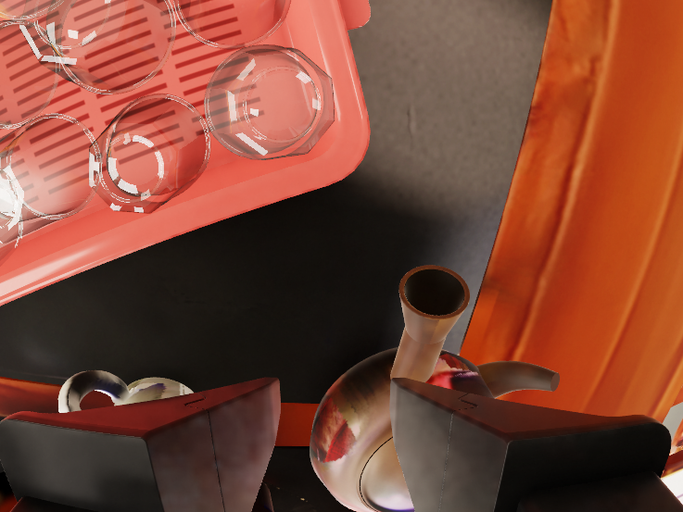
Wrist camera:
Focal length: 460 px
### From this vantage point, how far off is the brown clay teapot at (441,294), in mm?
Depth: 194 millimeters.

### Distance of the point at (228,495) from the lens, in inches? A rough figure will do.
Its depth is about 3 inches.

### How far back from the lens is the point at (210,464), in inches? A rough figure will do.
Estimated at 3 inches.

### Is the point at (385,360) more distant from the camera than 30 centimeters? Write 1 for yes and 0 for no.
0

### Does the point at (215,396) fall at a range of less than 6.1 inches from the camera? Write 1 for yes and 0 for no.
1

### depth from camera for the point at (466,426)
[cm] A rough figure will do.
It's 7 centimeters away.

